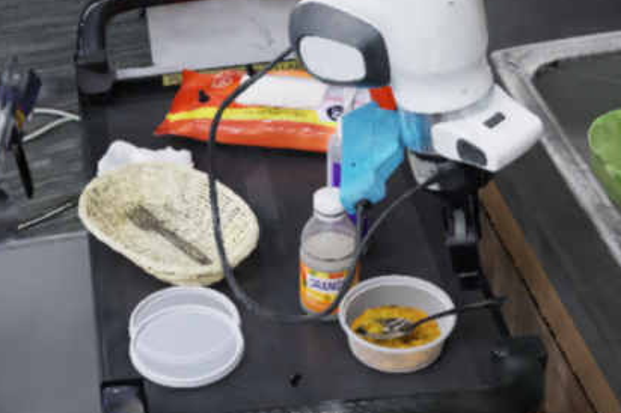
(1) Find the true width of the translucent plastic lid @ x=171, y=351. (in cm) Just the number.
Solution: 12
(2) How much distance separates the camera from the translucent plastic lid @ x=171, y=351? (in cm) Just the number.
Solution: 146
